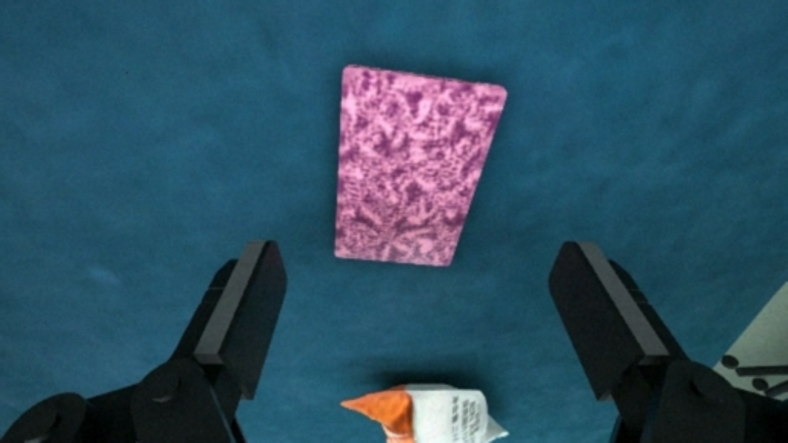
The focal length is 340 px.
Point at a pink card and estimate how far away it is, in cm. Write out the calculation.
Location: (405, 137)
Edge pixels: (338, 161), (478, 180)
Apparent span = sqrt((478 - 338)^2 + (180 - 161)^2) = 141 px
Actual span ≈ 5.7 cm
Depth = focal length * actual span / apparent span = 340 * 5.7 / 141 = 13.7 cm
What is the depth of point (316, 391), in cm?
25.8
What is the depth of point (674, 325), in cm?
21.5
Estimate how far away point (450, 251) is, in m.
0.164
